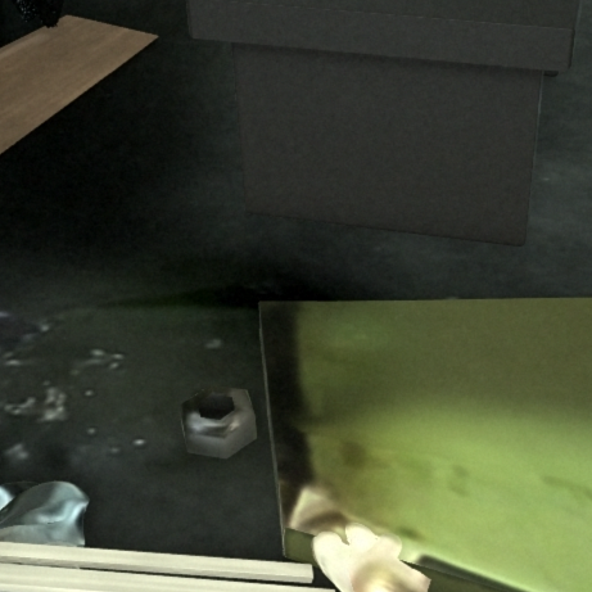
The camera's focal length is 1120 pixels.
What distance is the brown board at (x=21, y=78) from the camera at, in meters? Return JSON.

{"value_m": 1.081}

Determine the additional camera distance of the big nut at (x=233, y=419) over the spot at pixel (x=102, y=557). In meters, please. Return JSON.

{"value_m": 0.093}

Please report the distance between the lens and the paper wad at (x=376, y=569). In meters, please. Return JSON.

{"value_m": 0.567}

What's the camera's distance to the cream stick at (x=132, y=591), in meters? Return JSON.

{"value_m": 0.560}

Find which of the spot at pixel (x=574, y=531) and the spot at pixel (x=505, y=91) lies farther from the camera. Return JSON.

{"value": "spot at pixel (x=505, y=91)"}

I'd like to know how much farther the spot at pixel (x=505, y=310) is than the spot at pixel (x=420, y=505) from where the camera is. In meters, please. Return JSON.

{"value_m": 0.127}

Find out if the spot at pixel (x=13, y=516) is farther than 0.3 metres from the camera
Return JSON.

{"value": true}

